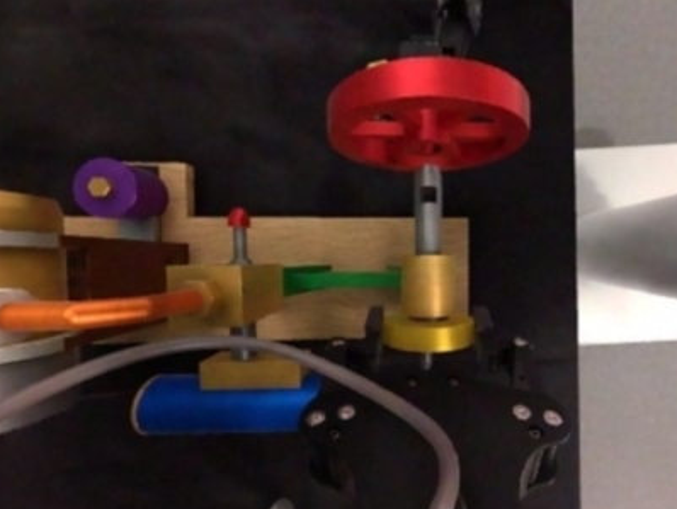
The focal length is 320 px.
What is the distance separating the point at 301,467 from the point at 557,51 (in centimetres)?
41.2

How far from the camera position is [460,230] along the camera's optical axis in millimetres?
237

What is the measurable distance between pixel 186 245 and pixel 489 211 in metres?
0.240

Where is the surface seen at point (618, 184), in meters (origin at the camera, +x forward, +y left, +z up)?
(0.596, -0.661, 0.167)

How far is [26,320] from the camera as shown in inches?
4.34

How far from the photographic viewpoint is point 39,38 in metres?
0.323

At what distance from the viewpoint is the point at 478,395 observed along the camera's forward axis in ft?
0.331

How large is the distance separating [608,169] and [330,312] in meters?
0.764

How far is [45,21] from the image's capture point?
0.323 metres

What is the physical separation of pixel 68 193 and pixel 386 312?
0.876 feet

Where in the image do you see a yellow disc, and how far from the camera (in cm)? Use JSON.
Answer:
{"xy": [460, 334], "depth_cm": 13.5}

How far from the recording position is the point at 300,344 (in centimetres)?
27.7

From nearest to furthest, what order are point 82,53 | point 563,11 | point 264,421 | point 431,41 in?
point 431,41 < point 264,421 < point 563,11 < point 82,53

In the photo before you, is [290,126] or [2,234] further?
[290,126]

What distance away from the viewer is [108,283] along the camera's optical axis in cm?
21.7

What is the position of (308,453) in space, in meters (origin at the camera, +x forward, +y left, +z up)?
(0.274, 0.017, -0.168)

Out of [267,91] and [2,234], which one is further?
[267,91]

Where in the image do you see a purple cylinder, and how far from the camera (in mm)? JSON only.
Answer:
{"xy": [138, 203], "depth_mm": 262}

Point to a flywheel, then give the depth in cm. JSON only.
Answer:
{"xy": [439, 118], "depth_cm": 14.4}

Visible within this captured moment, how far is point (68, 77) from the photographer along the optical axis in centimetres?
31.9
